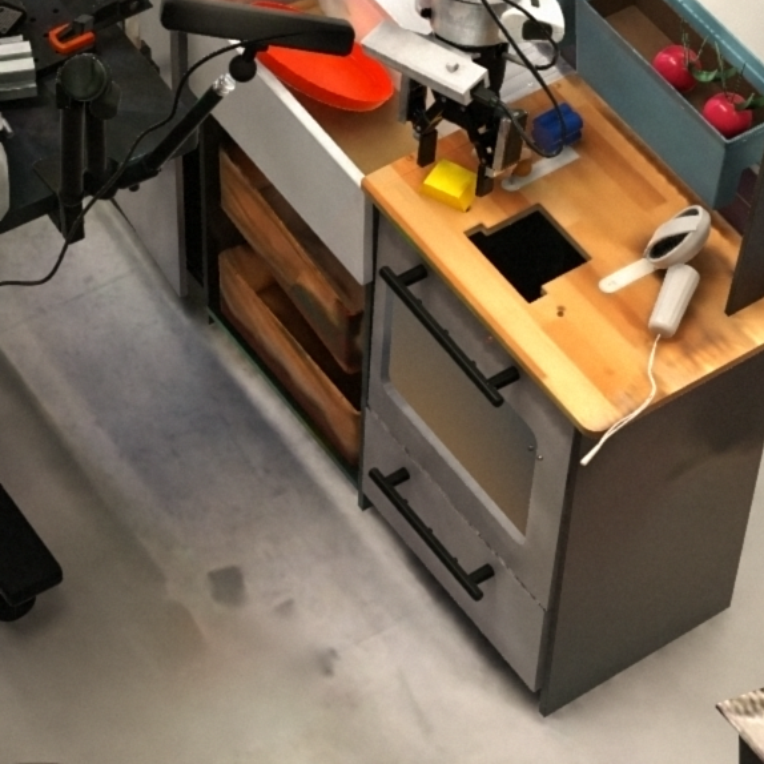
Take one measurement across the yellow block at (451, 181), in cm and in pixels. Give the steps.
Physical size ≈ 4.3 cm
Edges: (442, 203), (459, 166)
Size in the image = √((459 − 442)² + (203 − 166)²) = 41 px
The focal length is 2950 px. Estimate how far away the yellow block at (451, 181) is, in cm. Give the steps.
Depth = focal length × physical size / size in the image = 2950 × 4.3 / 41 = 309.4 cm
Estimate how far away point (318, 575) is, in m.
3.41
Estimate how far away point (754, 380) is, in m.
3.05
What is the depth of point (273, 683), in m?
3.32
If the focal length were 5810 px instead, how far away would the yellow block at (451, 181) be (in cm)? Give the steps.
Depth = focal length × physical size / size in the image = 5810 × 4.3 / 41 = 609.3 cm
